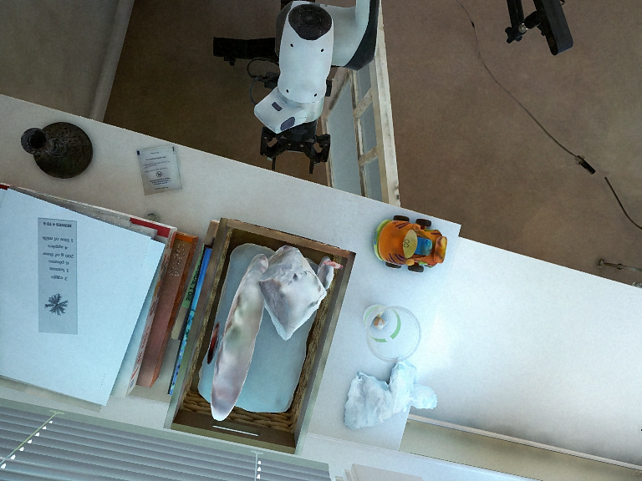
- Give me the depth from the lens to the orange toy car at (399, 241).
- 28.8 inches
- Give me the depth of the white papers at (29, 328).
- 24.1 inches
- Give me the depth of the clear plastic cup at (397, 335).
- 29.5 inches
